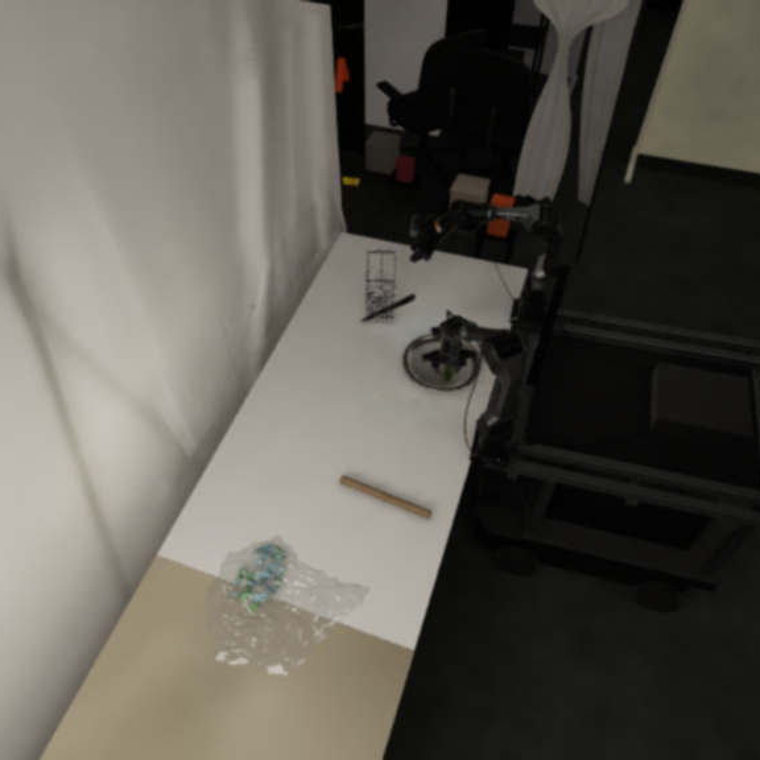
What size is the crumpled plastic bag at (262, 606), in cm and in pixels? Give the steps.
Real size ≈ 32.9 cm
Edge pixels: (215, 579), (321, 639)
Apparent size = √((321 − 215)² + (639 − 579)²) = 122 px
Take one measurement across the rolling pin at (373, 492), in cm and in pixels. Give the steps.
Real size ≈ 27.8 cm
Edge pixels: (340, 478), (429, 515)
Apparent size = √((429 − 340)² + (515 − 478)²) = 96 px
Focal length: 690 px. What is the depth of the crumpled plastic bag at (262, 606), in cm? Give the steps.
Depth = focal length × real size ÷ apparent size = 690 × 32.9 ÷ 122 = 186.1 cm
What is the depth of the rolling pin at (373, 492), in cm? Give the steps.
Depth = focal length × real size ÷ apparent size = 690 × 27.8 ÷ 96 = 199.8 cm
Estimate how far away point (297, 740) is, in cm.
160.9
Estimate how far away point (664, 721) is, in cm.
225.2
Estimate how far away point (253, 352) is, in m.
2.477
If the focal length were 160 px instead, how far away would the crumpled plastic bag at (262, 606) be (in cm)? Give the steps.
Depth = focal length × real size ÷ apparent size = 160 × 32.9 ÷ 122 = 43.1 cm
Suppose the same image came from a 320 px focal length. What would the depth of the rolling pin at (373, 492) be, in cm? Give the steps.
Depth = focal length × real size ÷ apparent size = 320 × 27.8 ÷ 96 = 92.7 cm
